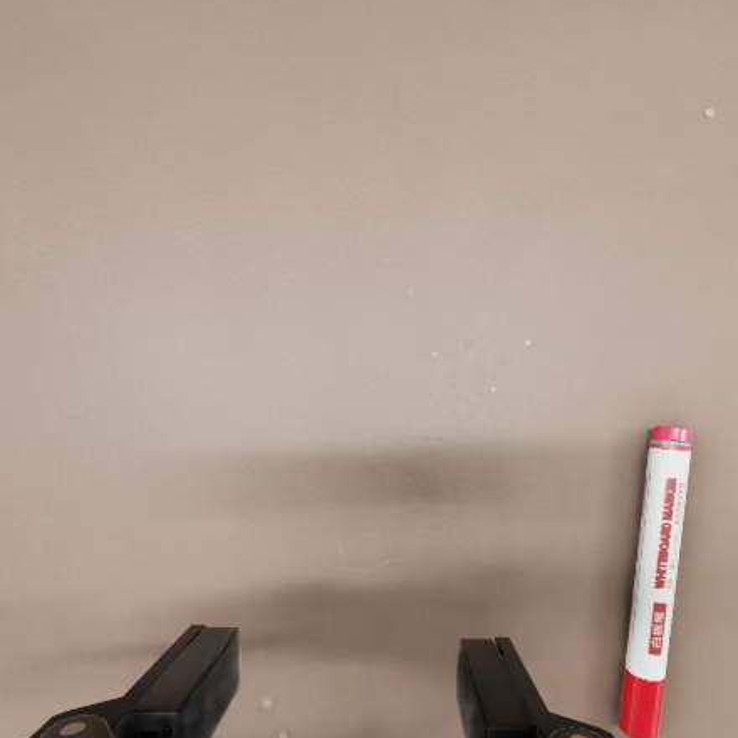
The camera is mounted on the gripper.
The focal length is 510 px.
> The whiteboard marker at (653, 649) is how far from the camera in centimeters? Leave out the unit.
22.7
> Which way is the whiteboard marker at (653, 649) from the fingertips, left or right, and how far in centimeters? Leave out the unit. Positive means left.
-12.9
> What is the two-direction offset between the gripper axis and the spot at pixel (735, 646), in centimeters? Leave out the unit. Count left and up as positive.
[-17.8, -3.4]
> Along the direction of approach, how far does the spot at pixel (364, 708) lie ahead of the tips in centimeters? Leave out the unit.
7.2
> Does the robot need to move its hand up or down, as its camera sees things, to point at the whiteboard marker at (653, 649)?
down
